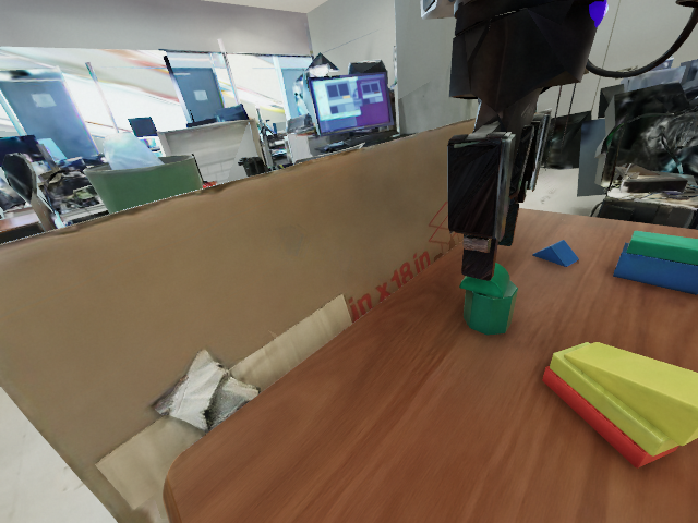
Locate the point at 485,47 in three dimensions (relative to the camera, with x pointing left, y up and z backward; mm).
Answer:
(-75, 117, -150)

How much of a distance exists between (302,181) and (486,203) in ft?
0.534

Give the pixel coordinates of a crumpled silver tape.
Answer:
(200, 391)

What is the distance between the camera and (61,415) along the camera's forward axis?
16.4 cm

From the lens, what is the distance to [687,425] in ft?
0.414

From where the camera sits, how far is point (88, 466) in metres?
0.172

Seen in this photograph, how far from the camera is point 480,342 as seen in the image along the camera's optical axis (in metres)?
0.239

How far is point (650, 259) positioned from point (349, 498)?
0.346m

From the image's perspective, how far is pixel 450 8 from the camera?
0.197 m

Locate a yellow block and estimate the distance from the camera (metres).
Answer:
(669, 386), 0.136 metres

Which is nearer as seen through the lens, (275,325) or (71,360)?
(71,360)

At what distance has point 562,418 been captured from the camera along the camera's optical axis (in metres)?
0.177

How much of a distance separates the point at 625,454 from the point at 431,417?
4.08 inches

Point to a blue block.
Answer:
[567, 257]

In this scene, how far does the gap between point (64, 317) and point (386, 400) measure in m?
0.211

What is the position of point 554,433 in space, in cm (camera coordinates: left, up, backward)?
(-12.7, -10.6, -17.0)

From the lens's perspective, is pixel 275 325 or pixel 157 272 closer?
pixel 157 272

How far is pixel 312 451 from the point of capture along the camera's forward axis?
0.581 feet

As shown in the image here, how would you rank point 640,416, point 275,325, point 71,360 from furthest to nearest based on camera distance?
1. point 275,325
2. point 71,360
3. point 640,416

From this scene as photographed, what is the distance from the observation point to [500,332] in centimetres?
24.3
